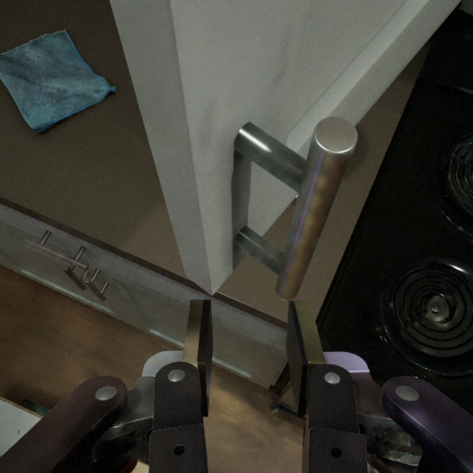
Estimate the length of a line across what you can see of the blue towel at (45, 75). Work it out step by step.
Actual size ~ 14.6 cm
Edge pixels: (13, 98), (78, 52)
Apparent size = sqrt((78 - 13)**2 + (98 - 52)**2) = 80 px
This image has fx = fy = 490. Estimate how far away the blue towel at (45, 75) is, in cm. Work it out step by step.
Depth = focal length * actual size / apparent size = 490 * 14.6 / 80 = 89.4 cm
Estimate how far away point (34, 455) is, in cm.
10.9
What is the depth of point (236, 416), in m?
1.552
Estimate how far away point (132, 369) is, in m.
1.602
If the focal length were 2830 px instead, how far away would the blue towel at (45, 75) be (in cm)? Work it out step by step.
Depth = focal length * actual size / apparent size = 2830 * 14.6 / 80 = 516.5 cm
